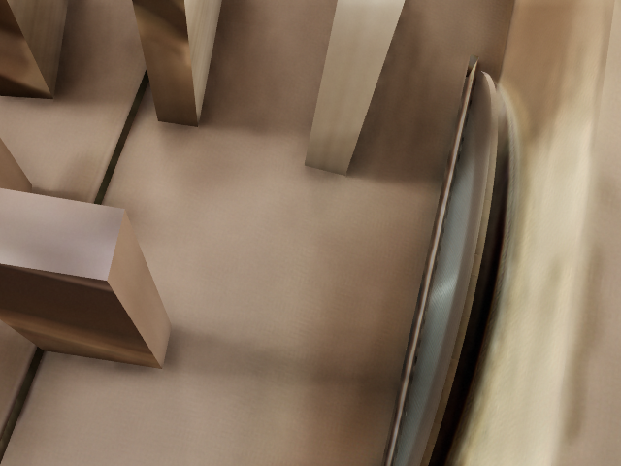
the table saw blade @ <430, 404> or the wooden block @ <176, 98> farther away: The wooden block.
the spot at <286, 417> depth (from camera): 26.1 cm.
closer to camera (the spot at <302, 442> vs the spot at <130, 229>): The spot at <130, 229>.
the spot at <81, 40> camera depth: 30.3 cm.
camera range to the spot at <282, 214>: 28.6 cm.
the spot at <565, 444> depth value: 18.6 cm.
